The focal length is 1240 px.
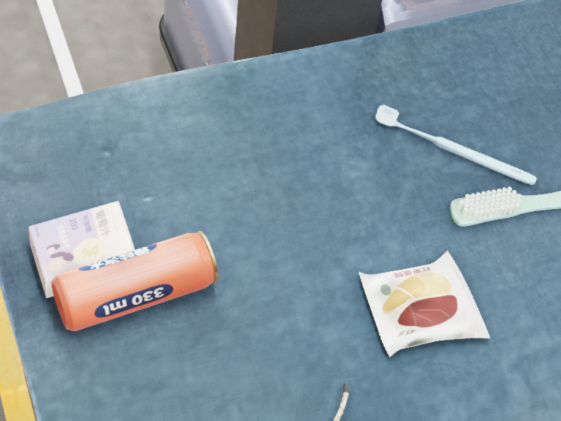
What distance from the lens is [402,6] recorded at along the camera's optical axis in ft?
5.408

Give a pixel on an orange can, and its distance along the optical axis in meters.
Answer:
(99, 281), 1.144 meters

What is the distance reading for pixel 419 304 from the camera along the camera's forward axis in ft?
3.921

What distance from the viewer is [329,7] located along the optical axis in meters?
1.521

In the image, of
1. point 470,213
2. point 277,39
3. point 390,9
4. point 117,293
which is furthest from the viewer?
point 390,9

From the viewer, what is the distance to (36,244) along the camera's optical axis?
3.899ft

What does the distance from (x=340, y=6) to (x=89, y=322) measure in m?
0.576

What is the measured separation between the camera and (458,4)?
1.671 meters

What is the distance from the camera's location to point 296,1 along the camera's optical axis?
1493mm

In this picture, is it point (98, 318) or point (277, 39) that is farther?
point (277, 39)

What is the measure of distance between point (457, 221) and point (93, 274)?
38.2cm

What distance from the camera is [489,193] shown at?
128.1 cm

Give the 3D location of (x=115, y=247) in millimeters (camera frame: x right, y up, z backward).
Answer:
(-160, -36, -1194)

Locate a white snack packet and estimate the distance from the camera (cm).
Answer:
[434,316], 119.0 cm

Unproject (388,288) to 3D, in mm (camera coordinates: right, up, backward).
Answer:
(105, -76, -1210)

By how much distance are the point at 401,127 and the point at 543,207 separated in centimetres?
17.4

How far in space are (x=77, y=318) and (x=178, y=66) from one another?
1.017 m

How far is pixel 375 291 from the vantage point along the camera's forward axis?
3.986ft

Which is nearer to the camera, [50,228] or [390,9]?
[50,228]

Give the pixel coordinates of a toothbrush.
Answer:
(388, 119)

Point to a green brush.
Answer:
(484, 210)
